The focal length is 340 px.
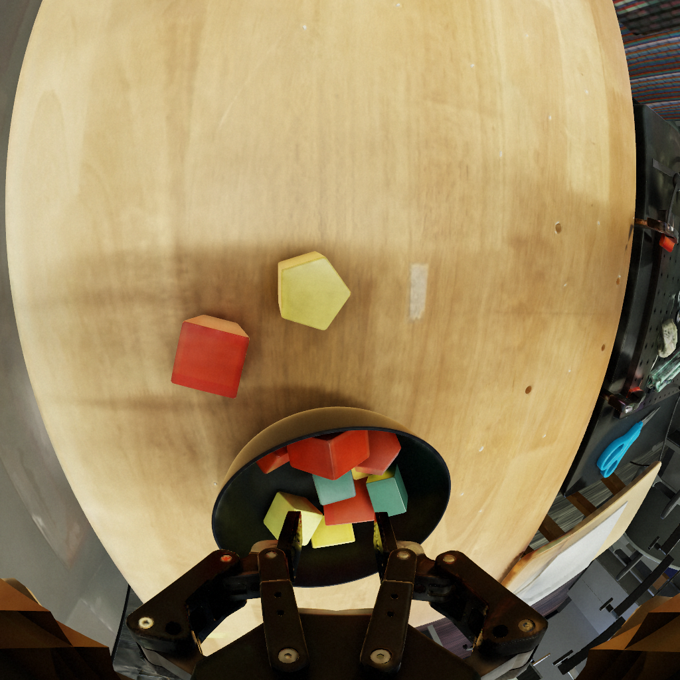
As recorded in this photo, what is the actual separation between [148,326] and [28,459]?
0.570m

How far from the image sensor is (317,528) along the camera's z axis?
256mm

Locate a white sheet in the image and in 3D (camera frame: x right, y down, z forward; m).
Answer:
(574, 562), at (0.531, 0.504, 0.512)

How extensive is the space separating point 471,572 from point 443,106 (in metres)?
0.274

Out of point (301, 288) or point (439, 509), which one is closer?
point (301, 288)

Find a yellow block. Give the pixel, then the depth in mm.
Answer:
[302,293], 176 mm

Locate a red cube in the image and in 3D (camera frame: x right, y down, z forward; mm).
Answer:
[207,347], at (-76, 4, 183)

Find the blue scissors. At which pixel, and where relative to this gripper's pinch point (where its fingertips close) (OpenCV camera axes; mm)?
(609, 461), offset (446, 99, 240)

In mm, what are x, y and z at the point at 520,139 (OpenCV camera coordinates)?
(148, -164, 213)

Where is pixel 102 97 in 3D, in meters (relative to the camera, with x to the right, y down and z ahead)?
(-0.155, -0.158, 0.140)

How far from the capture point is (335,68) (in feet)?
0.560

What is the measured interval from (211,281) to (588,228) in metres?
0.340

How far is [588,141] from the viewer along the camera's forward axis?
22.7 cm

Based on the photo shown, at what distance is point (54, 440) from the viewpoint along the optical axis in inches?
8.03

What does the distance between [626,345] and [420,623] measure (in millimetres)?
586

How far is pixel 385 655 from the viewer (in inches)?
2.49

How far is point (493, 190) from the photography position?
223 millimetres

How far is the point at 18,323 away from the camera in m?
0.170

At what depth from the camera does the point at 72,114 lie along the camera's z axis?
137 mm

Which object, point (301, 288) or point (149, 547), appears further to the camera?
point (149, 547)

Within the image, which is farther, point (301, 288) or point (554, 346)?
point (554, 346)
